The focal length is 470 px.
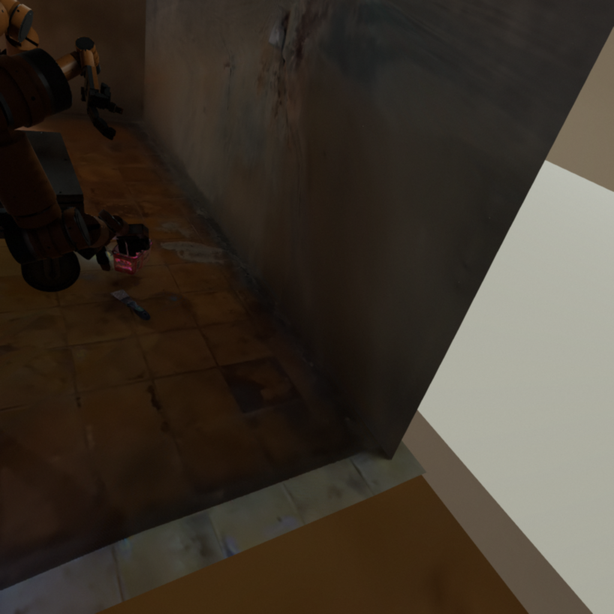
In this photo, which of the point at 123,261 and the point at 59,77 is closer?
the point at 59,77

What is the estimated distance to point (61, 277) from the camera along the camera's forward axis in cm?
156.1

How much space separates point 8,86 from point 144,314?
814 mm

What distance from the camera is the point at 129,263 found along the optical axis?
1.721 meters

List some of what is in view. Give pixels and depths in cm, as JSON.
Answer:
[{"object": "putty knife", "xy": [132, 304], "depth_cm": 159.1}]

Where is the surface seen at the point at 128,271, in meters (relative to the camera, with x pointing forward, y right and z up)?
(1.747, -0.672, 0.132)

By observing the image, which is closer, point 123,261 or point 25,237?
point 25,237

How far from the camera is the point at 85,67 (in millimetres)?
1907

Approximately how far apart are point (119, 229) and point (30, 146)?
0.409m

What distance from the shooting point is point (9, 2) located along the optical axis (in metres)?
1.574

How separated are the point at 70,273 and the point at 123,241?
0.718ft

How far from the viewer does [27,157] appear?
96.1 cm

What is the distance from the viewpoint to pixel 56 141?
1.634m

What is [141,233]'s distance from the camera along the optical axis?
154.7 centimetres

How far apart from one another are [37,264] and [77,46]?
105.5 cm

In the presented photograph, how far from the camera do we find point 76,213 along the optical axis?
3.593ft

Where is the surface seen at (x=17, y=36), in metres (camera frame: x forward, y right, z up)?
(1.613, -1.003, 0.939)

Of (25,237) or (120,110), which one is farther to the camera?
(120,110)
